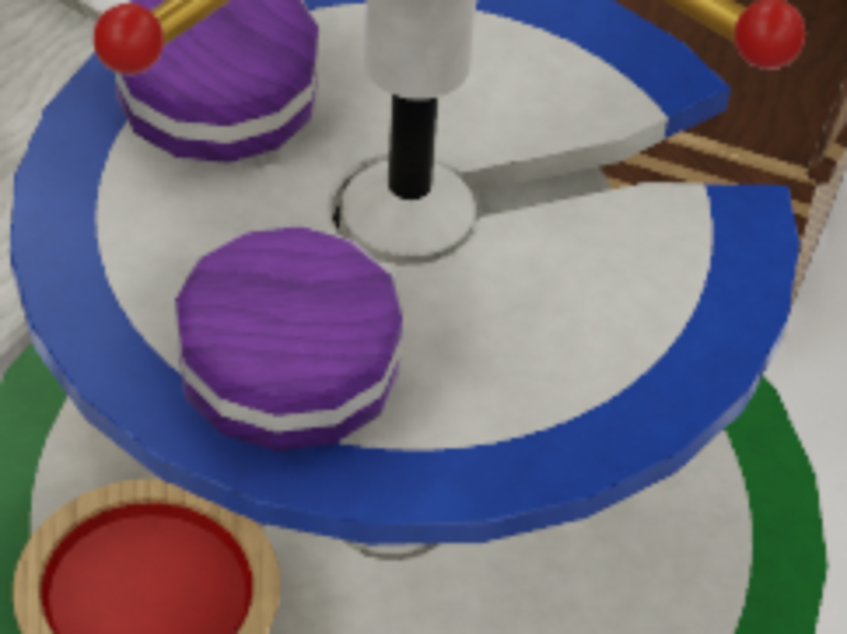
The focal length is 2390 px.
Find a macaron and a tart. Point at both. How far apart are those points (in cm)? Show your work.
Macaron: pixel (295, 331), depth ≈ 38.2 cm
Tart: pixel (173, 621), depth ≈ 46.3 cm
Gap in the image plane ≈ 5.9 cm
Depth gap = 46.3 − 38.2 = 8.1 cm
Distance = √(gap in the image plane² + depth gap²) = √(5.9² + 8.1²) = 10.0 cm
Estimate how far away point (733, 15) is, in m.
0.340
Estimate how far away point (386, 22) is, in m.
0.385
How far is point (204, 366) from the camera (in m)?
0.382
